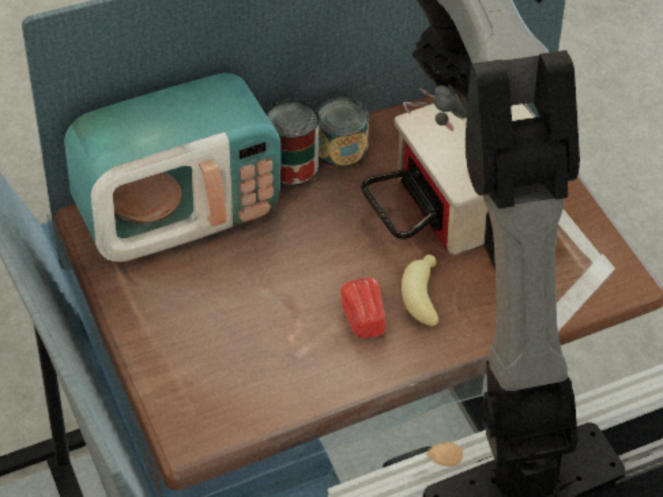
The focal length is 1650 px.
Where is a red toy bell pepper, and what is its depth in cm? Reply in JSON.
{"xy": [356, 298], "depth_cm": 179.0}
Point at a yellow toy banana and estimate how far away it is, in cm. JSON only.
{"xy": [419, 279], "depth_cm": 183.3}
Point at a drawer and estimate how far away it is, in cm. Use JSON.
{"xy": [410, 176], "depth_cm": 191.7}
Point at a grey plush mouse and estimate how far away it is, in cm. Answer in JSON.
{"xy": [451, 104], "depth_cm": 181.1}
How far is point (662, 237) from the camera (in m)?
2.83
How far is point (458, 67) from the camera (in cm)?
173.9
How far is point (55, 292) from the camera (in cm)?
192.3
